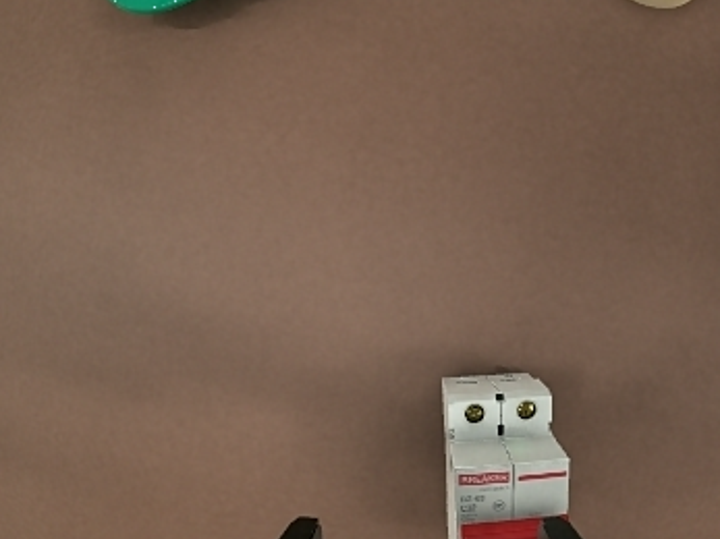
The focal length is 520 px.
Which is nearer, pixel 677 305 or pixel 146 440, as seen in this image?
pixel 677 305

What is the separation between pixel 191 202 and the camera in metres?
0.221

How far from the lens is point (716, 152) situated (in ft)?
0.638

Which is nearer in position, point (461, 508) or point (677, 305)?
point (461, 508)

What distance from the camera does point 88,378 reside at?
22.9cm

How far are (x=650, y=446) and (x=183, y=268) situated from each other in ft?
0.748

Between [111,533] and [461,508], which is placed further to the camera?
[111,533]

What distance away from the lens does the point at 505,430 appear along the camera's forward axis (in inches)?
6.51

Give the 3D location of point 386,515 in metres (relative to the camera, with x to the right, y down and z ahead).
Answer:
(0.010, 0.111, 0.214)

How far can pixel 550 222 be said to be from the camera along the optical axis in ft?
0.670

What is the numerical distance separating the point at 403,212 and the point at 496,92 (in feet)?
0.217

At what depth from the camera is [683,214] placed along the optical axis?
0.197 meters

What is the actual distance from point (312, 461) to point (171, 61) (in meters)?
0.196

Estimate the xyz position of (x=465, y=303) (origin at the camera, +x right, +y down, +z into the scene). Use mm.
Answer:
(44, 14, 209)

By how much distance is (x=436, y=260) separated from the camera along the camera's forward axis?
21.0 centimetres

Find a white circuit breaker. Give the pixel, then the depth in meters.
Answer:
[525,477], 0.142 meters

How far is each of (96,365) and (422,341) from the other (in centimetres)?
15.8

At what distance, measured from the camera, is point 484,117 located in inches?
8.13
